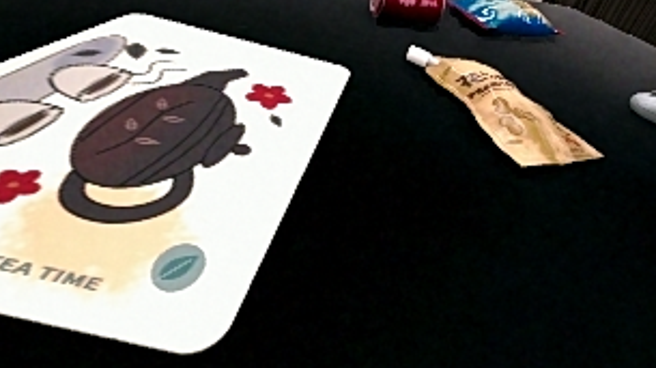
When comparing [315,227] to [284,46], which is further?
[284,46]

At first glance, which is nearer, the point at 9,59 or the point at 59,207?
the point at 59,207

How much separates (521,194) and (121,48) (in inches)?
12.58

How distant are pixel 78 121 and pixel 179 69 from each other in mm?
82

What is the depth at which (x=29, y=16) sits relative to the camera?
324 mm

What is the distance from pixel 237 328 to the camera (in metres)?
0.159

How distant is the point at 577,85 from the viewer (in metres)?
0.404

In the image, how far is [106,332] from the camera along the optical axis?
153mm

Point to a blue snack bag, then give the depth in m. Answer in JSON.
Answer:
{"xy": [497, 18], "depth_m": 0.489}

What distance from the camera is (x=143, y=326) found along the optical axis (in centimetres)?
15.5

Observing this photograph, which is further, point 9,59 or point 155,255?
point 9,59

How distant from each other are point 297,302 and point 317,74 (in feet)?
0.689

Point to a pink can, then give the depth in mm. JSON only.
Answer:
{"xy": [422, 7], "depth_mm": 442}

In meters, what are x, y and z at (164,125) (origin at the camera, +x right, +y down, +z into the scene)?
(-0.095, -0.038, 0.240)

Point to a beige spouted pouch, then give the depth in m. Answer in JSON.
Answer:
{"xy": [497, 104], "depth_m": 0.288}

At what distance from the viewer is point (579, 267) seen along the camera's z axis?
195mm

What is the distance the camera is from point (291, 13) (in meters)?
0.425

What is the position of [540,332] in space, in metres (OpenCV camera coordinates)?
(0.102, 0.069, 0.166)

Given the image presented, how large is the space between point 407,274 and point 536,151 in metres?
0.164

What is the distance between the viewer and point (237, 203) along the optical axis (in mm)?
202
